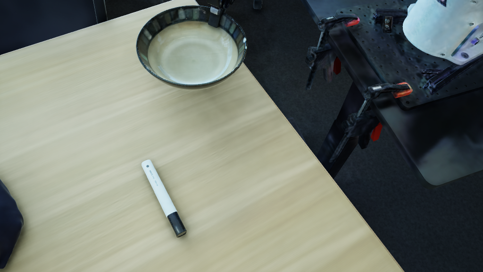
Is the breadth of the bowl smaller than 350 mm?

yes

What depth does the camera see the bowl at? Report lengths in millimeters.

708 mm

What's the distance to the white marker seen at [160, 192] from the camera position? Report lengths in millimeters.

573 mm

